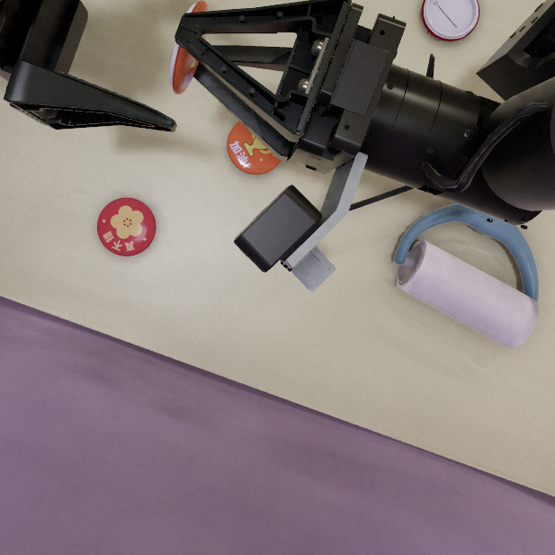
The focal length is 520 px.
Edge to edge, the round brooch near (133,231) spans 0.050 m.
